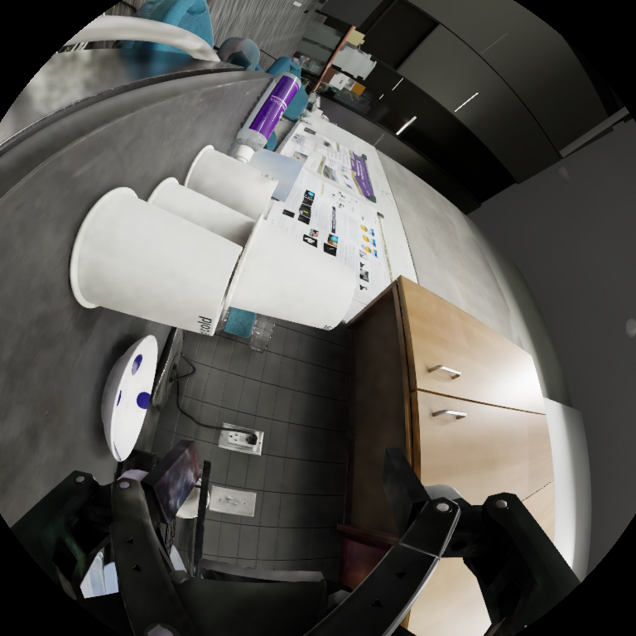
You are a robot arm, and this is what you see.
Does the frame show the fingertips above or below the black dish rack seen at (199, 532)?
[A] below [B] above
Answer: [B] above
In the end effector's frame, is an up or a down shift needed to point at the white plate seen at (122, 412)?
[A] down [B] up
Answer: [A] down
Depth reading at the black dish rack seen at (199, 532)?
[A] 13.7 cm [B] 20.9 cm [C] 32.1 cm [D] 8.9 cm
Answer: [B] 20.9 cm
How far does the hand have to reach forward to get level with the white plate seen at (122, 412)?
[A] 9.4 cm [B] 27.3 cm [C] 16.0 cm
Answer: [A] 9.4 cm
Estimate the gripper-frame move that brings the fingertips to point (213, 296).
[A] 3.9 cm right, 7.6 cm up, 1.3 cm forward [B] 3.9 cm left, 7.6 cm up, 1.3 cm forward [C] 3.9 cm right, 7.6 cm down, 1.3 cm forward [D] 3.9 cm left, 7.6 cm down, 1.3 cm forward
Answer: [B] 3.9 cm left, 7.6 cm up, 1.3 cm forward
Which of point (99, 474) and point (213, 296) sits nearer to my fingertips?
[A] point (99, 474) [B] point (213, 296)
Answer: [B] point (213, 296)
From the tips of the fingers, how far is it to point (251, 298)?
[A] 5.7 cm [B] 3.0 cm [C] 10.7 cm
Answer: [C] 10.7 cm
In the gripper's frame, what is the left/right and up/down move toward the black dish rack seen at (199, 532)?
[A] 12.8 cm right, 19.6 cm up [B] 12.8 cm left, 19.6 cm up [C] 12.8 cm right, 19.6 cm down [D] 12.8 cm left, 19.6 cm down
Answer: [D] 12.8 cm left, 19.6 cm down
